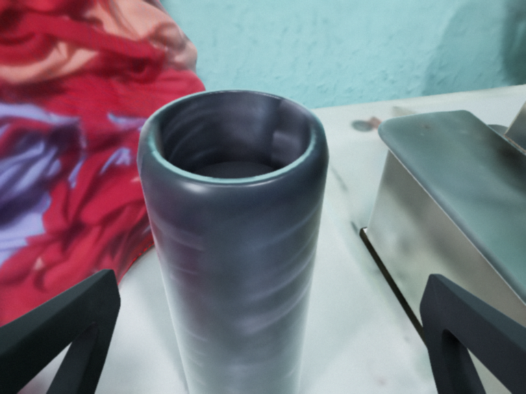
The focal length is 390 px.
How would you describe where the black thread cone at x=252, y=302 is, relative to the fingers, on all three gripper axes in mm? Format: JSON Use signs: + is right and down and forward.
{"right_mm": -6, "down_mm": 16, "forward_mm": 9}
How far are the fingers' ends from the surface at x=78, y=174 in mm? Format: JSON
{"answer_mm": 203}
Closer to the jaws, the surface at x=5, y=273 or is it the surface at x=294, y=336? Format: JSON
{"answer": "surface at x=294, y=336"}
